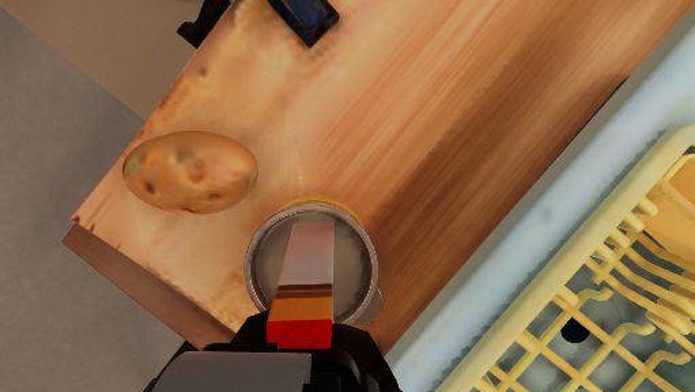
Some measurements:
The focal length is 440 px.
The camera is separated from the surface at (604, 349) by 23 cm.
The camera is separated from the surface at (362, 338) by 12 cm.
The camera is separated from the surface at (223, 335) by 27 cm.
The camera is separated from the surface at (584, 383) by 23 cm.
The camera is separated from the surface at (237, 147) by 22 cm.
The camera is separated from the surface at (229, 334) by 27 cm.
